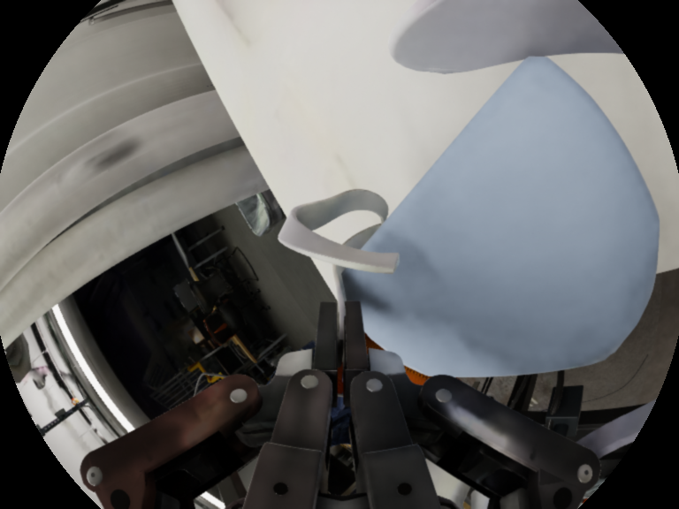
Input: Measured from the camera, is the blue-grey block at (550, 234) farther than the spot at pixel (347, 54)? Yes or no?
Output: no
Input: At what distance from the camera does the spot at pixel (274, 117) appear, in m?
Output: 0.277 m
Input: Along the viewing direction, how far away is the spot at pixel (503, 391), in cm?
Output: 116.4 cm
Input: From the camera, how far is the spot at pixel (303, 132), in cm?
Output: 25.7 cm
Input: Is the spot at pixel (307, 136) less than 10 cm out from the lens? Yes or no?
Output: no
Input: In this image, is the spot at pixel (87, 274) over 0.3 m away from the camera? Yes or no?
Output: yes
